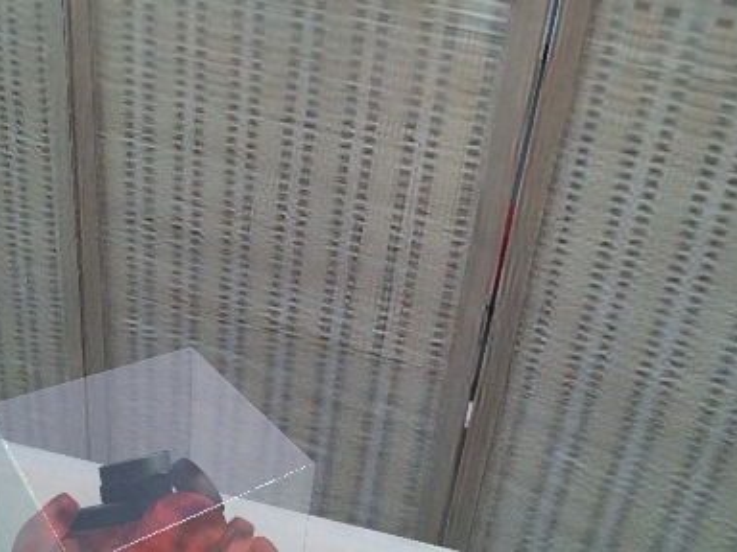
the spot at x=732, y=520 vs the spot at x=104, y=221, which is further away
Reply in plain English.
The spot at x=104, y=221 is the more distant one.
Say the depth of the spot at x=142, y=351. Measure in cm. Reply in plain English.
Approximately 114.2 centimetres.
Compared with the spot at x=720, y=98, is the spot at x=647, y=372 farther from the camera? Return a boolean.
true
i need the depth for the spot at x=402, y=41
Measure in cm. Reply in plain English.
Its depth is about 85.1 centimetres.
